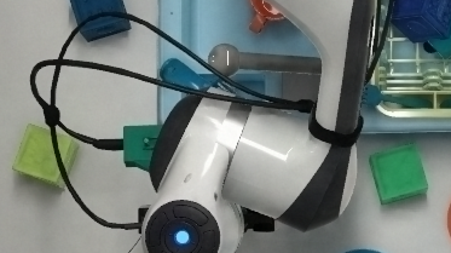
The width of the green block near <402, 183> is 6 cm.
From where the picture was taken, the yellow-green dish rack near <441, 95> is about 192 cm away.
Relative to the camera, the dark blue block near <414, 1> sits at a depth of 189 cm.
